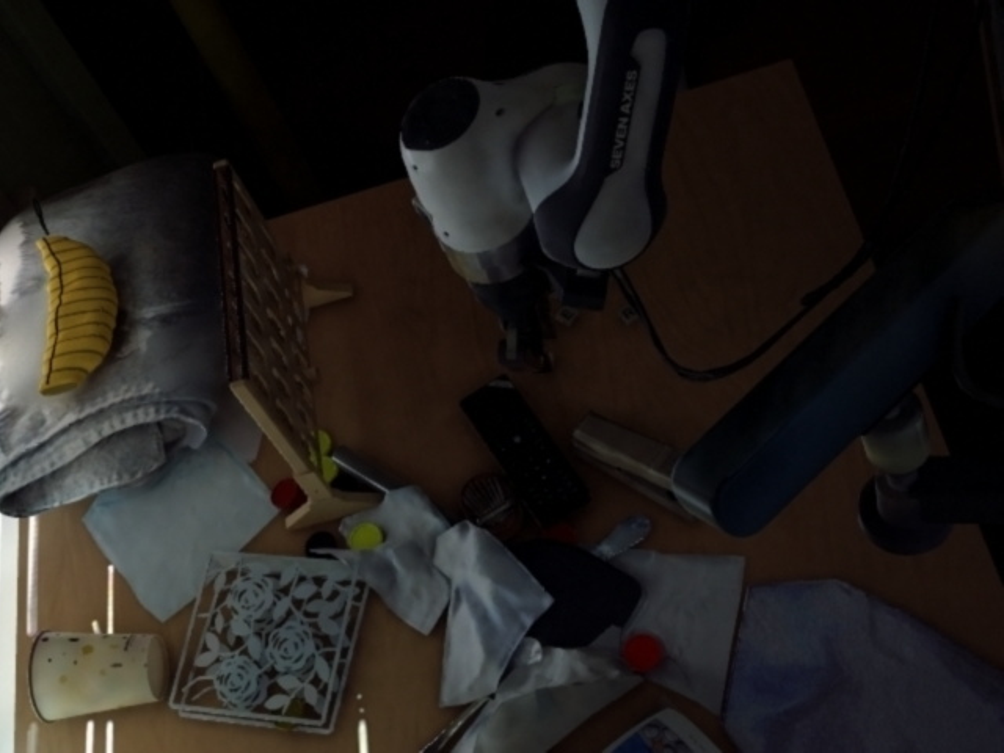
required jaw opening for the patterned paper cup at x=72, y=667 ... 7 cm
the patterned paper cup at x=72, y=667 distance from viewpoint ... 131 cm
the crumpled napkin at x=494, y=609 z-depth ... 126 cm
